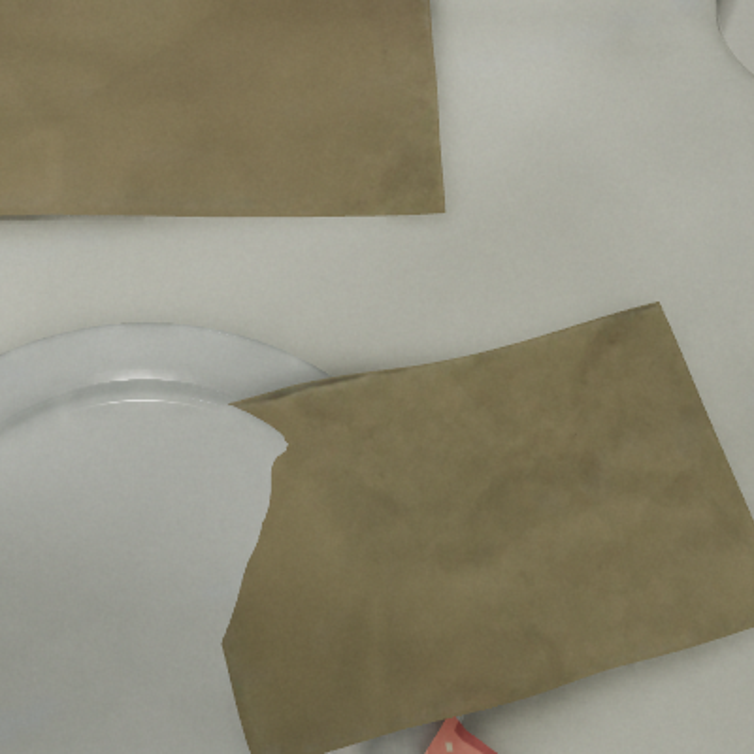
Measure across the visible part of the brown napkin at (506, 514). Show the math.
Actual span ~ 15.3 cm
Edge pixels: (239, 588), (725, 455)
Apparent span = sqrt((725 - 239)**2 + (588 - 455)**2) = 504 px
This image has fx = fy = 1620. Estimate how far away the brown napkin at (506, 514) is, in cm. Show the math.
Depth = focal length * actual span / apparent span = 1620 * 15.3 / 504 = 49.2 cm
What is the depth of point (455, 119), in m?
0.536
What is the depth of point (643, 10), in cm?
56.1
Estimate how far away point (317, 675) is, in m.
0.440
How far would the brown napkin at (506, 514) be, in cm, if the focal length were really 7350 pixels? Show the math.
Depth = focal length * actual span / apparent span = 7350 * 15.3 / 504 = 223.1 cm
